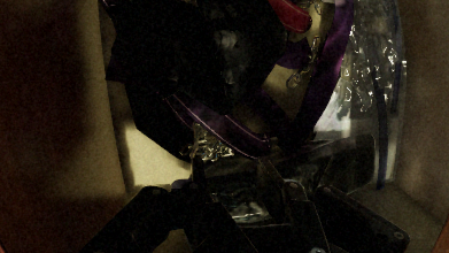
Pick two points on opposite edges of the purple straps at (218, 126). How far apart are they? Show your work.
True size ~ 10.9 cm
Endpoints: (160, 98), (267, 150)
Size in the image = sqrt((267 - 160)**2 + (150 - 98)**2) = 119 px
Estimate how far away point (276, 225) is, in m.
0.10
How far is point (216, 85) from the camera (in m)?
0.19
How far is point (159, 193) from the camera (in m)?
0.12
